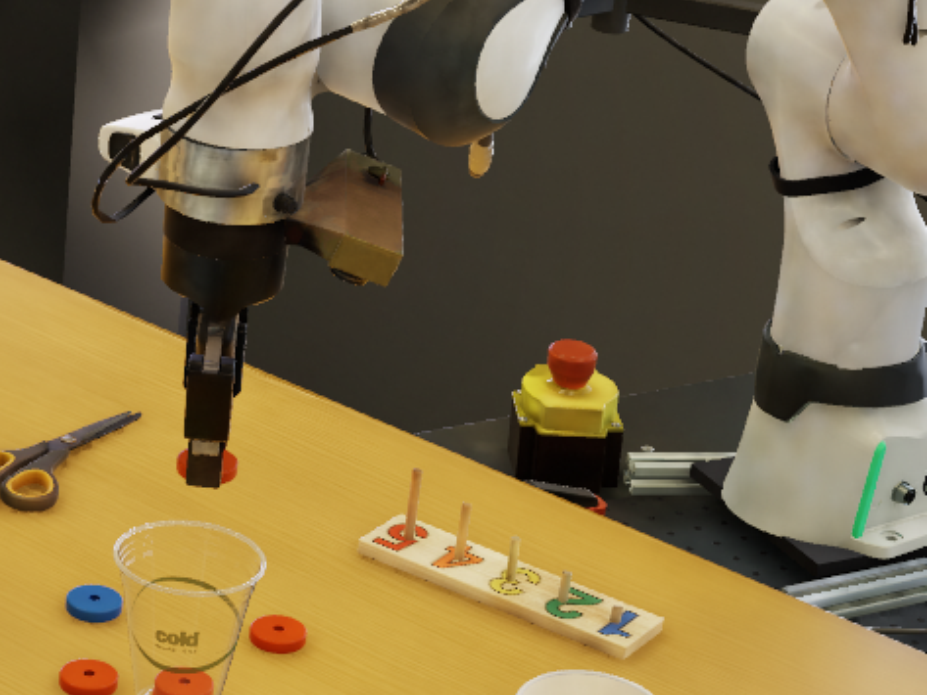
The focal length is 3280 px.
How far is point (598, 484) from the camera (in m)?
2.586
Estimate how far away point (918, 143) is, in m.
2.253
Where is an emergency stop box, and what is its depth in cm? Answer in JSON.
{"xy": [555, 429], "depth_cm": 256.7}
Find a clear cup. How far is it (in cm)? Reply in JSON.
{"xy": [169, 568], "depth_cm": 208.0}
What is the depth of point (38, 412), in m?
2.436
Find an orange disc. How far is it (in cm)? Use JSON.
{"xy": [267, 639], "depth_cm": 214.8}
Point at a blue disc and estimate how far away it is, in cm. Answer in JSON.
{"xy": [89, 609], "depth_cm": 216.5}
